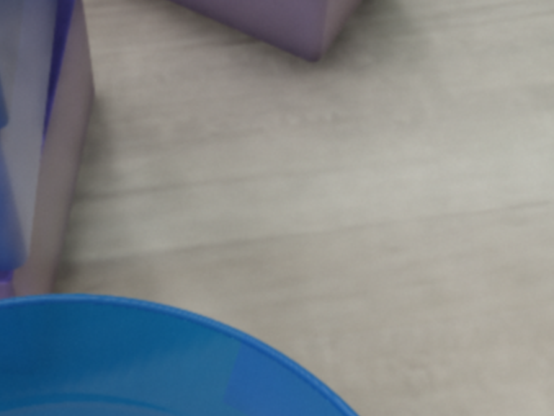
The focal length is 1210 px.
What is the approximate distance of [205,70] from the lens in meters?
0.291

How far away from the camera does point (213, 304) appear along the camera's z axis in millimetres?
256

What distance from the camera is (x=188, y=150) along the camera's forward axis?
0.910ft

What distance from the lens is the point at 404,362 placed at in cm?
25.0

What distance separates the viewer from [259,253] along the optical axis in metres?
0.263

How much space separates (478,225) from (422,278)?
0.019 meters

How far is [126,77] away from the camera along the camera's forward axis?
288 millimetres

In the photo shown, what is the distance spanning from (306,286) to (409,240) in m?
0.026

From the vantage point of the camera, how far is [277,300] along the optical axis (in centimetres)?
25.7

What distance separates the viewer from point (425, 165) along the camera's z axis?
0.279 meters

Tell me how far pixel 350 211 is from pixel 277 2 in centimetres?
5.3

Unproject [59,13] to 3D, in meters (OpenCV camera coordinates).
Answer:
(-0.044, -0.040, 0.248)

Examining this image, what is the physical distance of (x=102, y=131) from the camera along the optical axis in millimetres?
279

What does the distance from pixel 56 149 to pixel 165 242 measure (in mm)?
35

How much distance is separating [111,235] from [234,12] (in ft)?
0.216

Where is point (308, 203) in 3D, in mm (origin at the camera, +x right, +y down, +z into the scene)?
(7, -1, 271)

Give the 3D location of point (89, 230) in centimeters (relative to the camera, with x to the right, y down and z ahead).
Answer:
(-4.1, 0.5, 26.4)
